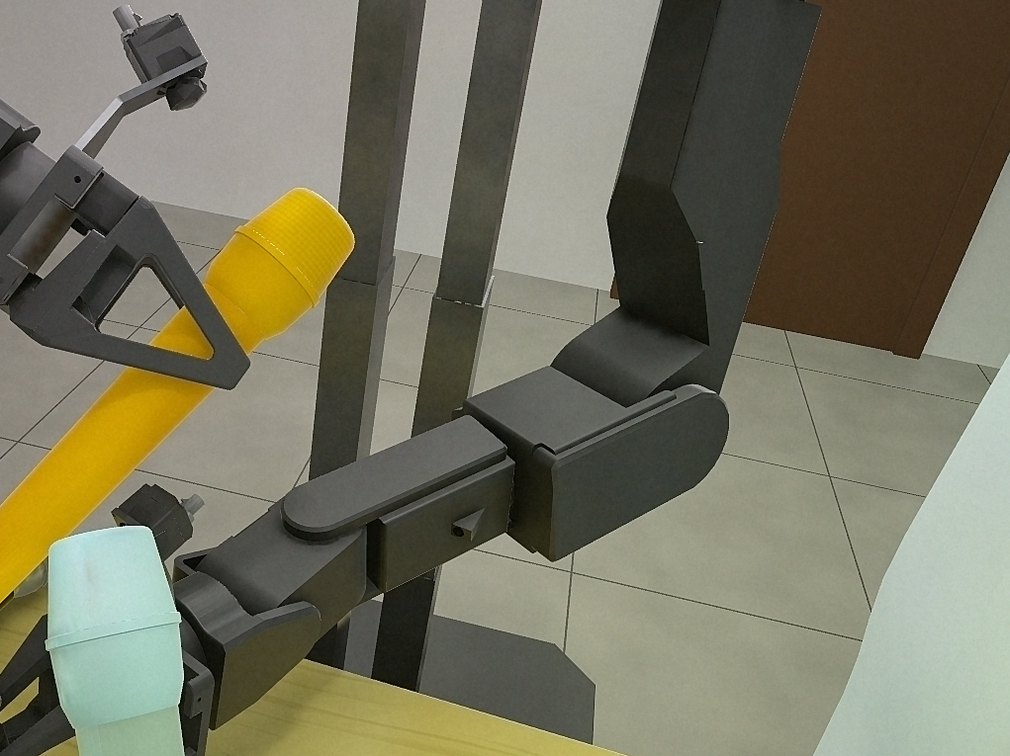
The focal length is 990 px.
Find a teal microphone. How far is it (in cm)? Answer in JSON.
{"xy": [98, 602], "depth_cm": 31.8}
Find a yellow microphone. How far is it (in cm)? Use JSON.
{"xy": [82, 469], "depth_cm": 39.0}
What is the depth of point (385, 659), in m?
1.060
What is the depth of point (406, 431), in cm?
235.2
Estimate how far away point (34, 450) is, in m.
2.105
